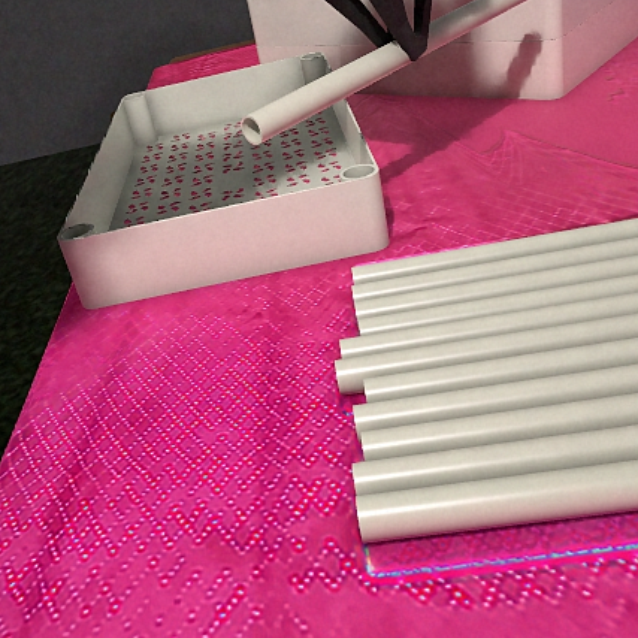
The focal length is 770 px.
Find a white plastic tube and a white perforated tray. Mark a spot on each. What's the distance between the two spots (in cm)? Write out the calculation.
White plastic tube: at (326, 93), depth ≈ 45.4 cm
White perforated tray: at (224, 230), depth ≈ 49.4 cm
Difference in the image plane ≈ 9.9 cm
Depth difference = 49.4 - 45.4 = 4.0 cm
Straight-line distance = √(difference in the image plane² + depth difference²) = √(9.9² + 4.0²) = 10.7 cm
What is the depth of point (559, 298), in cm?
38.7
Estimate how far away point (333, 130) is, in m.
0.722
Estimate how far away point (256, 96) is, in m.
0.812
